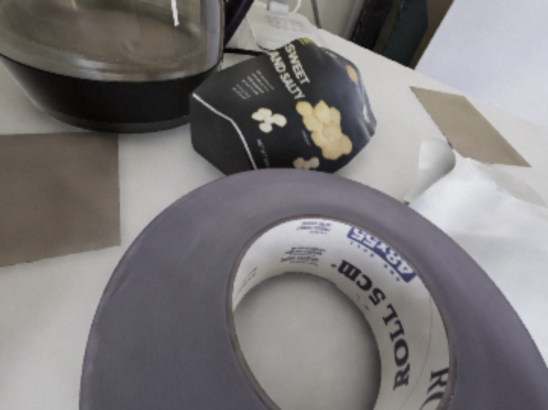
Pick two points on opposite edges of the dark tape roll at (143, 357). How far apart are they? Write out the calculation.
True size ≈ 14.6 cm
Edges: (88, 338), (532, 338)
Apparent size = 532 - 88 = 444 px
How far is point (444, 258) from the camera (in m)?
0.114
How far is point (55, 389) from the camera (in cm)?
10.0
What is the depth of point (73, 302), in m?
0.119
